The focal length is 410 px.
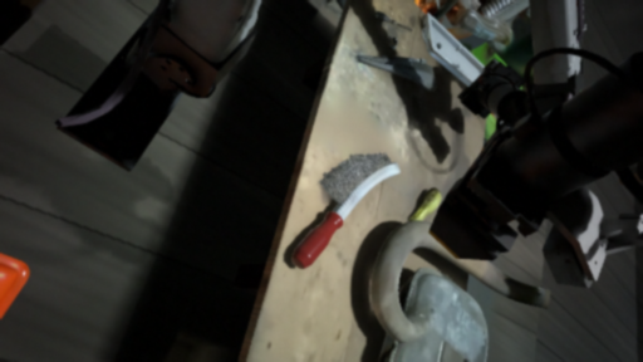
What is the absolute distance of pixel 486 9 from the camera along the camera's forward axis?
106.3 centimetres

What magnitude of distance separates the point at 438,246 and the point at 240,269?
0.358 metres

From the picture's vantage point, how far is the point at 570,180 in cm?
27.6

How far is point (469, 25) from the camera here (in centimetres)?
104.2

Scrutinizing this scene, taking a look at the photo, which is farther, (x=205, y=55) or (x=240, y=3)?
(x=205, y=55)

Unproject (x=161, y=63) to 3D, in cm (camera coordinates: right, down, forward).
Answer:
(-14.4, -10.6, 36.7)

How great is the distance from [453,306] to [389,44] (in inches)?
18.80

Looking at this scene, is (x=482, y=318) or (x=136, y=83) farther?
(x=482, y=318)

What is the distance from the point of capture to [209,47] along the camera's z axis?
0.336 m

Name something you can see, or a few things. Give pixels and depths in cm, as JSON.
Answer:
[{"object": "wire brush", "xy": [342, 190], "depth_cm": 60.1}, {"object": "white bracket", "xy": [438, 45], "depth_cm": 85.6}, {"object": "yellow green screwdriver", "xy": [433, 197], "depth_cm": 73.8}, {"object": "grey exhaust muffler", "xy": [418, 316], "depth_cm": 59.3}]

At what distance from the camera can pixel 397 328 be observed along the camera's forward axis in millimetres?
571

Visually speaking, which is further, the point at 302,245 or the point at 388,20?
the point at 388,20

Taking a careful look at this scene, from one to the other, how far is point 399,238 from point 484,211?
307 millimetres

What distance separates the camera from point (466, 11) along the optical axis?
1027 mm

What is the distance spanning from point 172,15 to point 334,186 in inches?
12.88

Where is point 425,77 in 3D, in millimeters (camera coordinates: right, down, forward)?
(206, -206, 808)

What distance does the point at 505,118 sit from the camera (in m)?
0.672

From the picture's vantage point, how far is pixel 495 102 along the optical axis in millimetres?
676
